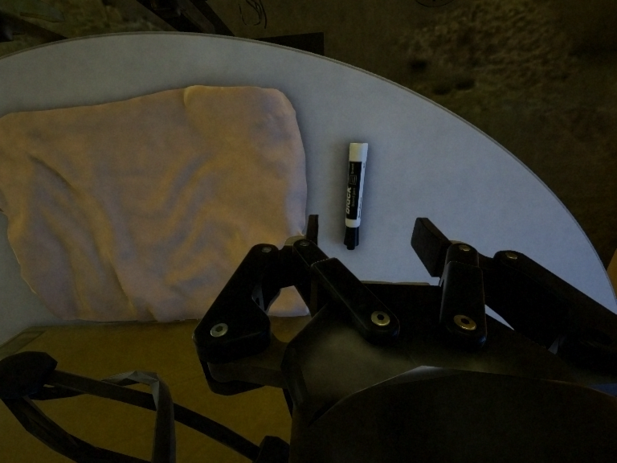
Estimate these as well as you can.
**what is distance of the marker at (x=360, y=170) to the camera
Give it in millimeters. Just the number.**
255

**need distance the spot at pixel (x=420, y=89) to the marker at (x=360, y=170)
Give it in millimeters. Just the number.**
822

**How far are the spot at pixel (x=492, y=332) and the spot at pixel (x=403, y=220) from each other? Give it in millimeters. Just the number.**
227

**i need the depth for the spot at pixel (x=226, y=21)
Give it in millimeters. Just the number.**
809

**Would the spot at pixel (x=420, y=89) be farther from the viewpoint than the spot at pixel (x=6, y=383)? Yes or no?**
Yes.

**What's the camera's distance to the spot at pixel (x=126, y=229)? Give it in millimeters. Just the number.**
304

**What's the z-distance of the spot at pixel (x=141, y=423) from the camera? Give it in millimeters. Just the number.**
232

